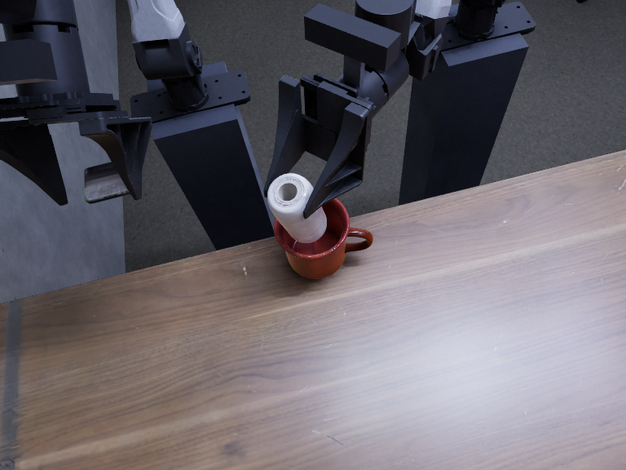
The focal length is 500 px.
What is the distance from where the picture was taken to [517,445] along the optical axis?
0.553 meters

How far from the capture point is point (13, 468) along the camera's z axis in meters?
0.589

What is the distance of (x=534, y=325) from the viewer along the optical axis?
2.017 feet

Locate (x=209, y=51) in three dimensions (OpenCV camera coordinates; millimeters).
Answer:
(-444, -789, 2166)

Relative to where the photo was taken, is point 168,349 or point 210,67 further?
point 210,67

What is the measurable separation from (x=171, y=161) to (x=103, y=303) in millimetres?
292

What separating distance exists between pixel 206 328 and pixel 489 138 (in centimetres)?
71.3

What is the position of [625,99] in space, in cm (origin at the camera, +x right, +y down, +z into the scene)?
(114.8, -49.5, 184.5)

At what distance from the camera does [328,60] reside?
207.6 cm

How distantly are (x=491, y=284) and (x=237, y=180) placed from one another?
20.31 inches

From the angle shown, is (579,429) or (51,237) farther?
(51,237)

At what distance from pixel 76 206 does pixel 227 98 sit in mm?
824

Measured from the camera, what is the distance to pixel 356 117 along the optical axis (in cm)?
46.7

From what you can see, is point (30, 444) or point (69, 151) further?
point (69, 151)

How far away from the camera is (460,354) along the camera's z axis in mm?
606

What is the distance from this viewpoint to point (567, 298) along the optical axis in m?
0.627

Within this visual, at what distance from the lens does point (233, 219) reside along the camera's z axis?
1071 millimetres
